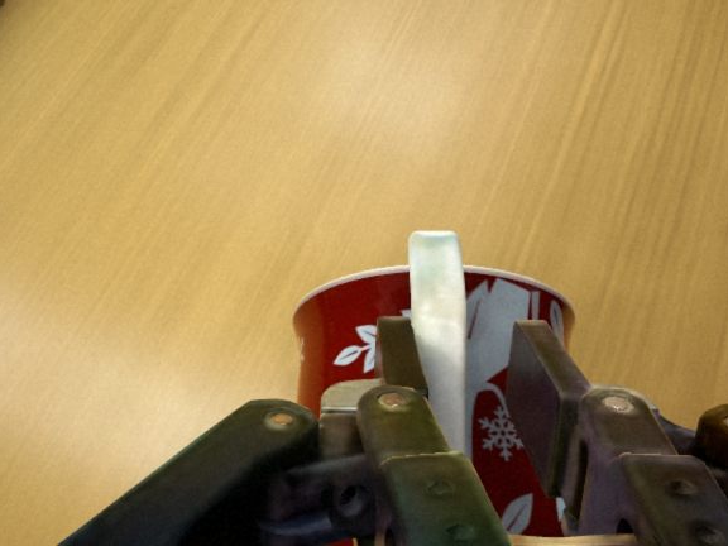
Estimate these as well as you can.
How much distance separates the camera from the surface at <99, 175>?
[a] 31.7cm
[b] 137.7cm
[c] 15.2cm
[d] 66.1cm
a
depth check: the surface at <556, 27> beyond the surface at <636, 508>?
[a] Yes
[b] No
a
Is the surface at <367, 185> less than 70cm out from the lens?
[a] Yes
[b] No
a
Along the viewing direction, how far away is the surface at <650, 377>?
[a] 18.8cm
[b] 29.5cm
b
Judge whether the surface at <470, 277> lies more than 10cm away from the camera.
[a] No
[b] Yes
b
